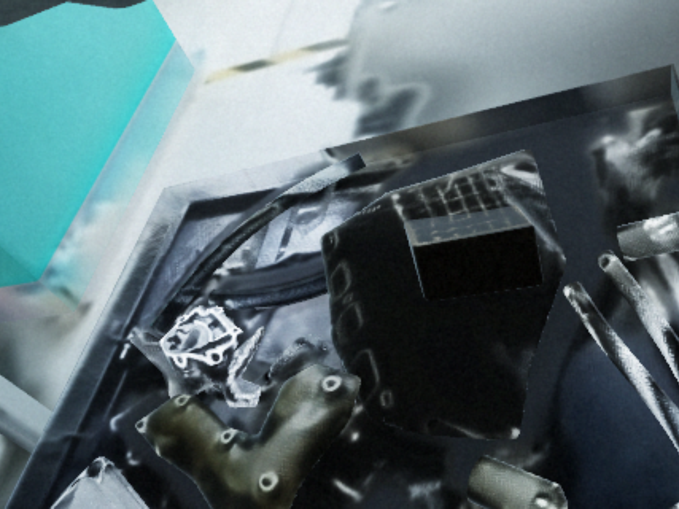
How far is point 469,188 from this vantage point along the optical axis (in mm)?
628

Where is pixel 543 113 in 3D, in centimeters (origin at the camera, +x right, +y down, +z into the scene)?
(24.8, -17.2, 76.4)

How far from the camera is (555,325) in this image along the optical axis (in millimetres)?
583

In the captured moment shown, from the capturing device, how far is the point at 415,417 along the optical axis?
0.53 meters

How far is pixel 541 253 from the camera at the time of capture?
56.4 cm

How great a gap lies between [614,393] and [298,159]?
1.664 feet

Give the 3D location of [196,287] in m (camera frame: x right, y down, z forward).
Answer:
(-0.182, 0.041, 0.784)

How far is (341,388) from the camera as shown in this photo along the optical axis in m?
0.54

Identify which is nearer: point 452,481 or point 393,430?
point 452,481

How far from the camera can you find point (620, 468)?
0.48m

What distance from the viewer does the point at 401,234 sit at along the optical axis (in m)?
0.64

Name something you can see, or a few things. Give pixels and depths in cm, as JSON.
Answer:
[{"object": "black curved strips", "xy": [247, 226], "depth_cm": 82.1}, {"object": "brown cast housing", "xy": [301, 422], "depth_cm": 53.2}, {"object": "silver pump housing", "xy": [202, 339], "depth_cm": 70.5}, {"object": "black boxy engine component", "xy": [449, 296], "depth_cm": 56.5}]

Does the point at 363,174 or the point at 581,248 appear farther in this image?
the point at 363,174

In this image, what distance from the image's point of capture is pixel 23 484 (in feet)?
2.13

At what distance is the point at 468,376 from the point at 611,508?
14.1 centimetres

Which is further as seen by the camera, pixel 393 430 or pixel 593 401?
pixel 393 430

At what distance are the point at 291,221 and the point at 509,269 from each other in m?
0.36

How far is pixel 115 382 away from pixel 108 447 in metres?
0.09
